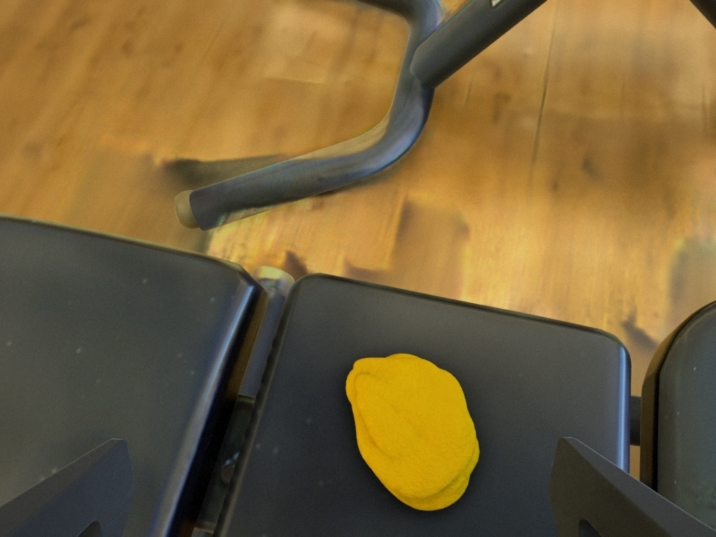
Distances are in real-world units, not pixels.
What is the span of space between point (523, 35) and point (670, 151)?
0.353 m

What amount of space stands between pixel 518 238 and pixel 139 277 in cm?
64.4

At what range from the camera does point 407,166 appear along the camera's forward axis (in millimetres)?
954

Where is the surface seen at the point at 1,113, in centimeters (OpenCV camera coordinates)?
(-70.4, -30.6, 111.1)

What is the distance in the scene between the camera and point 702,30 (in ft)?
3.364

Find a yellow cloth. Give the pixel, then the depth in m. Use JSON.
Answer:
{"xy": [407, 397], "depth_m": 0.296}

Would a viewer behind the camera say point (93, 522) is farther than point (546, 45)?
No

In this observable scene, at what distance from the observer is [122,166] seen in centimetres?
101.8

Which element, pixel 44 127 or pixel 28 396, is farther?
pixel 44 127

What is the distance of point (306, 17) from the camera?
3.772ft

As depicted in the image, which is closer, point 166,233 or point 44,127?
point 166,233

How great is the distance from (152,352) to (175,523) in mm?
97

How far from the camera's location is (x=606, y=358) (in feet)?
1.070

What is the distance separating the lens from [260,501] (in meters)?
0.299

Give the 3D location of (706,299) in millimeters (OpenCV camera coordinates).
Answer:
(497, 43, 796)

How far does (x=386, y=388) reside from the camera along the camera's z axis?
0.299 meters

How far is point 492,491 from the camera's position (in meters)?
0.294

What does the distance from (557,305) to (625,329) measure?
0.097 meters
